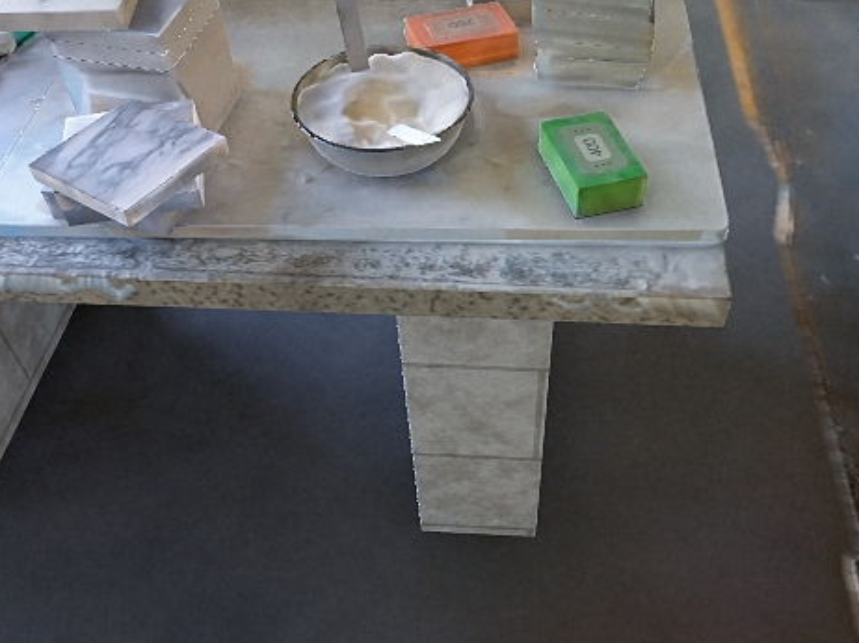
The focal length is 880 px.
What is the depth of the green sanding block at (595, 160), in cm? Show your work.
True span ≈ 6.3 cm
Edge pixels: (555, 183), (626, 144)
Span in the image = √((626 - 555)² + (183 - 144)²) = 81 px
Distance from the camera = focal length · true span / span in the image = 880 · 6.3 / 81 = 68.4 cm
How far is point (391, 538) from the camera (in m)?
1.45
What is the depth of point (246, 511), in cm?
148.7
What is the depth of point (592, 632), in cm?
134.2
